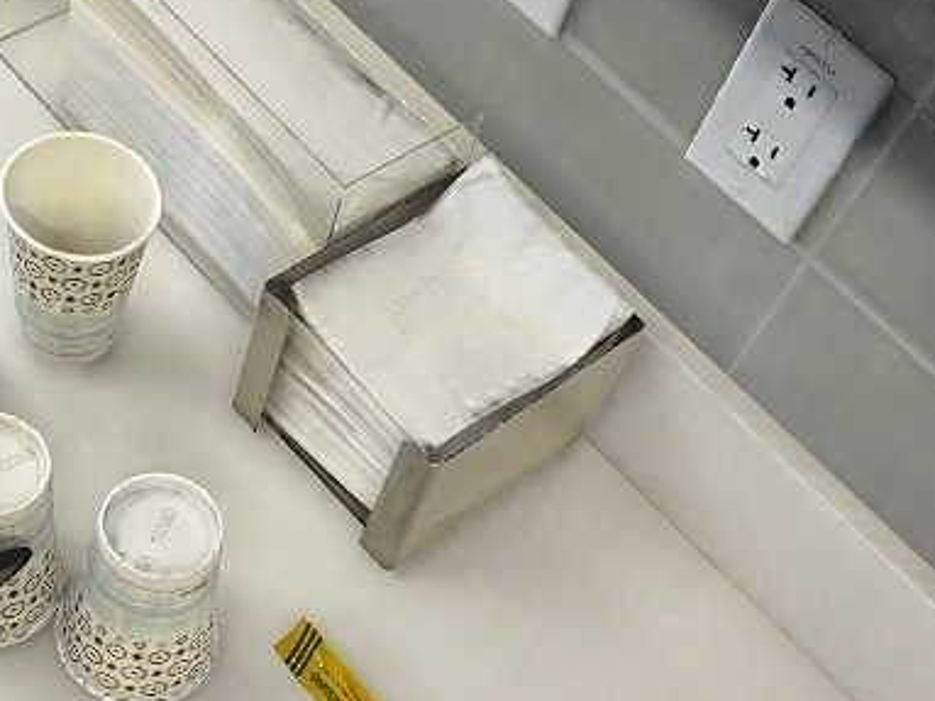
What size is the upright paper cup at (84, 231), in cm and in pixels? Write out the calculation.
True size ~ 12.9 cm
Endpoints: (71, 132), (102, 353)
Apparent size = sqrt((102 - 71)**2 + (353 - 132)**2) = 223 px
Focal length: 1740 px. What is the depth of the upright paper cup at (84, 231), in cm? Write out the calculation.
Depth = focal length * true size / apparent size = 1740 * 12.9 / 223 = 100.7 cm
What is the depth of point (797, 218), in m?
0.851
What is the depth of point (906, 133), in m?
0.782
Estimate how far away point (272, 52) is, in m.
0.989
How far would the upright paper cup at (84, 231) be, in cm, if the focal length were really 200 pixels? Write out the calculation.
Depth = focal length * true size / apparent size = 200 * 12.9 / 223 = 11.6 cm
